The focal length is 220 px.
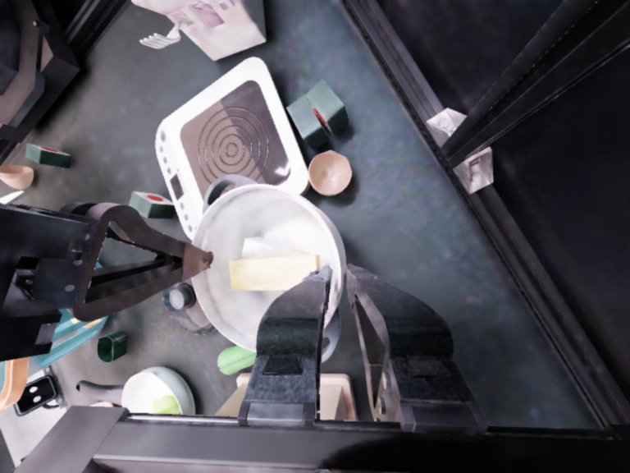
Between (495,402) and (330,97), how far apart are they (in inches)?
13.08

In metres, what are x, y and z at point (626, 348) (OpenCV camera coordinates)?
(0.216, 0.078, 0.152)

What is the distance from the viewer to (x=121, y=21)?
30.9cm

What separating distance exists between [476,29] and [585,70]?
0.295 feet

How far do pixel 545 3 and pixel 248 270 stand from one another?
0.688ft

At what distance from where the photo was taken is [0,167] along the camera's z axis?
36.8 centimetres

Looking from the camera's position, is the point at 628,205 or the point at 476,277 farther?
the point at 476,277

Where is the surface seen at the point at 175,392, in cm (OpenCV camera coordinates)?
(-18.6, 20.7, 29.2)

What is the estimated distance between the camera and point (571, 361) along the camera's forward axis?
0.179 m

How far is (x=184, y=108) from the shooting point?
0.252m

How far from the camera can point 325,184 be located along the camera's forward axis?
0.790 ft

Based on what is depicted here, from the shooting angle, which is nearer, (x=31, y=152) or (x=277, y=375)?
(x=277, y=375)

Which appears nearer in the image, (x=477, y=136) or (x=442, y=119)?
(x=477, y=136)

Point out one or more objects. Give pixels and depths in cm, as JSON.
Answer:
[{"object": "green block", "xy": [316, 139], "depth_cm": 22.3}, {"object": "brown eggshell", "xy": [330, 181], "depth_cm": 24.1}]

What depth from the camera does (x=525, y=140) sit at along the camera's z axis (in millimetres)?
137

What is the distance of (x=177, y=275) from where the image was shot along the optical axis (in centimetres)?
13.9

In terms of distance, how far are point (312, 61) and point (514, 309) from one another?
0.322m

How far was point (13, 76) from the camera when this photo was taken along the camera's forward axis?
1.015 feet
